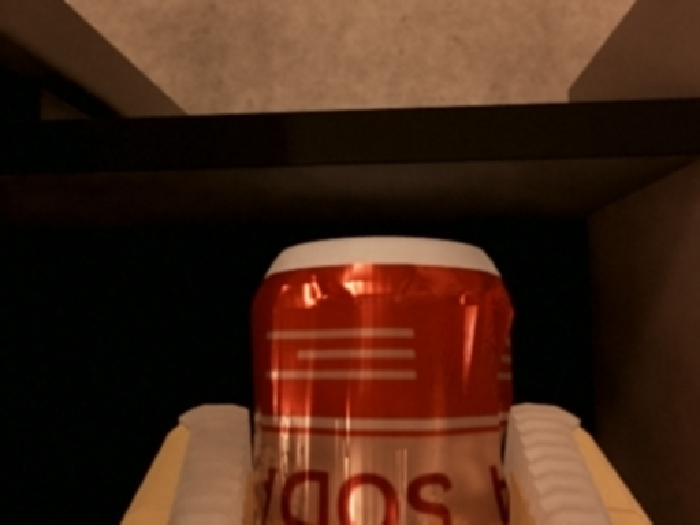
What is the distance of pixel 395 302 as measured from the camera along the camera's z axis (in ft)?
0.449

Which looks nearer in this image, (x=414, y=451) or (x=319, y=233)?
(x=414, y=451)

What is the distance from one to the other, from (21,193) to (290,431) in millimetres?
106

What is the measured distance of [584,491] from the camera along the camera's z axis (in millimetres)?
124

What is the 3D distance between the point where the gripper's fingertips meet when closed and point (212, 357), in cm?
10.2

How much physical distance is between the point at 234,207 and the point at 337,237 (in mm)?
54

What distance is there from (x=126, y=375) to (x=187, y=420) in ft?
0.377

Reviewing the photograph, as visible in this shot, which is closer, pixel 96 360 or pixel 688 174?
pixel 688 174

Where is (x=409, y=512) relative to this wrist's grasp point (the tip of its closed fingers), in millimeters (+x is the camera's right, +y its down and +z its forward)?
(4, 0, -48)

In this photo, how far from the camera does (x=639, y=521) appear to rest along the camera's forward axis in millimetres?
120

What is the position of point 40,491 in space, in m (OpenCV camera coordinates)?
(-0.119, 0.088, 0.260)

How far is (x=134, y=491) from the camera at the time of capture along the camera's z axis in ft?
0.844

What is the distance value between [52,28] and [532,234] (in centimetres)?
17.2

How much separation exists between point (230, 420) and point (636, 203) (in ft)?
0.434

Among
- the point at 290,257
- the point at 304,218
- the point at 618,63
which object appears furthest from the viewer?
the point at 304,218

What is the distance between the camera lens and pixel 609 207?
226 millimetres

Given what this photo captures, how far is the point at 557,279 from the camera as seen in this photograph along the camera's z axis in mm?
251

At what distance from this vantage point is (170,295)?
262 millimetres

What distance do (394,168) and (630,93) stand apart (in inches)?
3.54

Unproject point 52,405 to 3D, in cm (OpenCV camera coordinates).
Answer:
(-11.5, 5.5, 26.2)

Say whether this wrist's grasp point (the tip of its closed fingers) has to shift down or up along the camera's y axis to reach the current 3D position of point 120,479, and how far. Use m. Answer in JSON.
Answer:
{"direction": "down", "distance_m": 0.035}

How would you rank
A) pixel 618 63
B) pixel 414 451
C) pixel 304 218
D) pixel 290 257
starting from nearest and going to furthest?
1. pixel 414 451
2. pixel 290 257
3. pixel 618 63
4. pixel 304 218

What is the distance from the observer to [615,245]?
0.722ft

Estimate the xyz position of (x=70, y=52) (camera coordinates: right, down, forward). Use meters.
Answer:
(-0.077, -0.058, 0.188)

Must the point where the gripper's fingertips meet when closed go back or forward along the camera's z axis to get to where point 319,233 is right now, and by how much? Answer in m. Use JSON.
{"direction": "forward", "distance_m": 0.082}

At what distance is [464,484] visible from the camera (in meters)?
0.137

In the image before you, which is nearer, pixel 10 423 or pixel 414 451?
pixel 414 451
